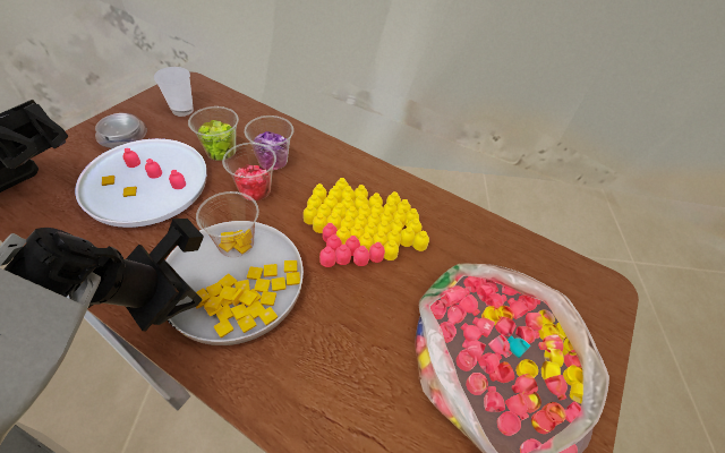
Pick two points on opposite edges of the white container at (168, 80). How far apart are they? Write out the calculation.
Physical size ≈ 6.4 cm
Edge pixels: (165, 97), (190, 83)
Apparent size = √((190 - 165)² + (97 - 83)²) = 29 px
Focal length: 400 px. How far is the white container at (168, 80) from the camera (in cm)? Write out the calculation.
Depth = focal length · physical size / apparent size = 400 · 6.4 / 29 = 88.3 cm
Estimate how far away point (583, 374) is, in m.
0.59
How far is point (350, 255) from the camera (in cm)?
71.7
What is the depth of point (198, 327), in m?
0.62
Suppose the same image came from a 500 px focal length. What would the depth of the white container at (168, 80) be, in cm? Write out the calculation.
Depth = focal length · physical size / apparent size = 500 · 6.4 / 29 = 110.3 cm
